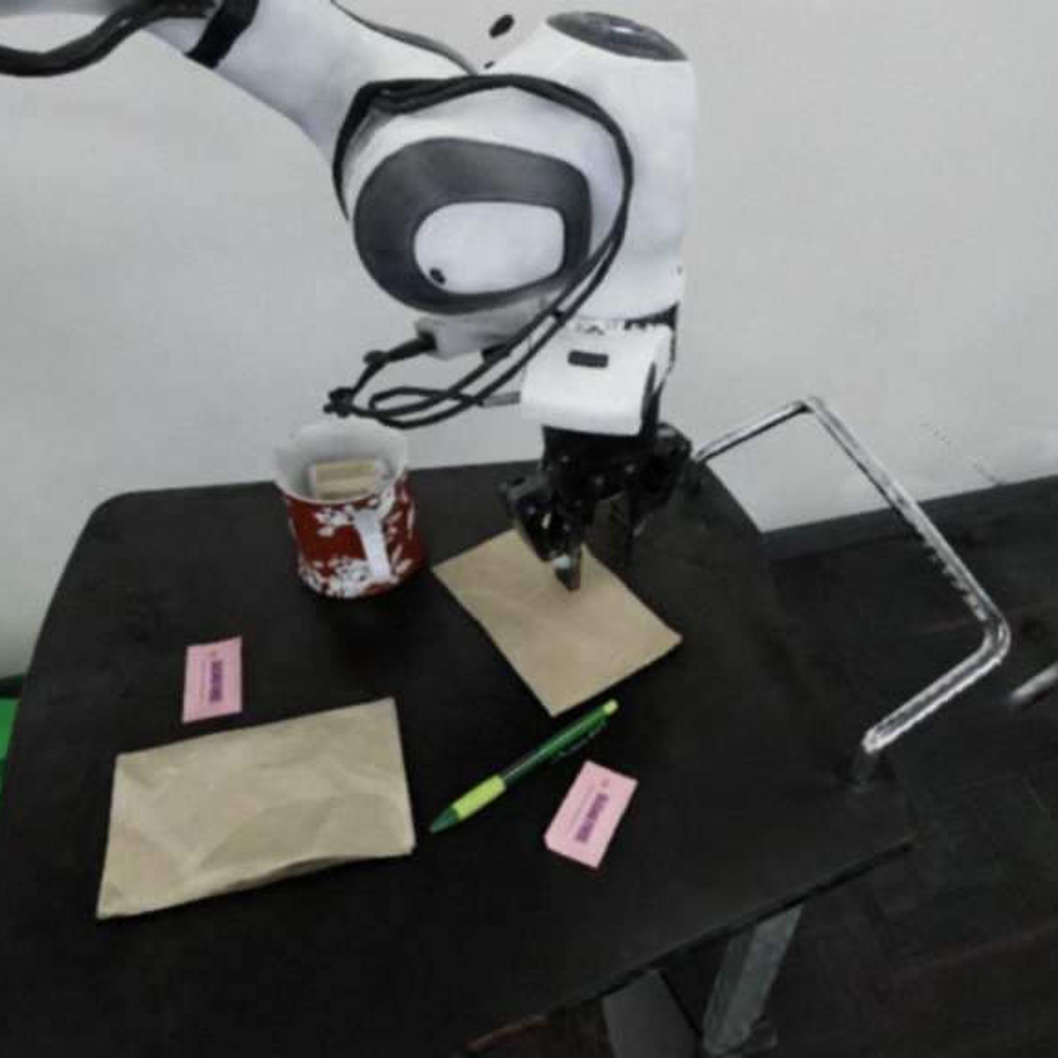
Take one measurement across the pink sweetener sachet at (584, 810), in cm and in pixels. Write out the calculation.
Real size ~ 3.5 cm
Edge pixels: (564, 801), (617, 826)
Size in pixels = sqrt((617 - 564)**2 + (826 - 801)**2) = 59 px
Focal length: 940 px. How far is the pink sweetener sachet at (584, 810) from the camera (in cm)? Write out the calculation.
Depth = focal length * real size / size in pixels = 940 * 3.5 / 59 = 55.8 cm
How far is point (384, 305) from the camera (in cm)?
140.3
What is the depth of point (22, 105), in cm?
109.8
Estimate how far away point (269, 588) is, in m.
0.68
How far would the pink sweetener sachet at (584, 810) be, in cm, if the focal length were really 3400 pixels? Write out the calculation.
Depth = focal length * real size / size in pixels = 3400 * 3.5 / 59 = 201.7 cm
